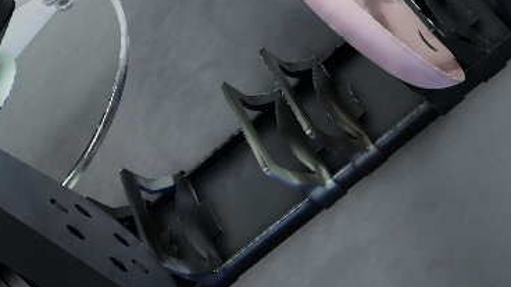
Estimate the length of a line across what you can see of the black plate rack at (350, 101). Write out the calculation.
True size ≈ 13.2 cm
Edges: (259, 48), (369, 174)
Size in pixels = sqrt((369 - 259)^2 + (174 - 48)^2) = 167 px
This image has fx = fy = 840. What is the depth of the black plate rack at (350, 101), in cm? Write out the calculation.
Depth = focal length * true size / size in pixels = 840 * 13.2 / 167 = 66.4 cm
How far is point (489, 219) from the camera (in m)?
0.577
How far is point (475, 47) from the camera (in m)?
0.617
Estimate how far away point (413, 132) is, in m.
0.643
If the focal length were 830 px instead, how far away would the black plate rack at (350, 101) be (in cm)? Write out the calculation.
Depth = focal length * true size / size in pixels = 830 * 13.2 / 167 = 65.6 cm
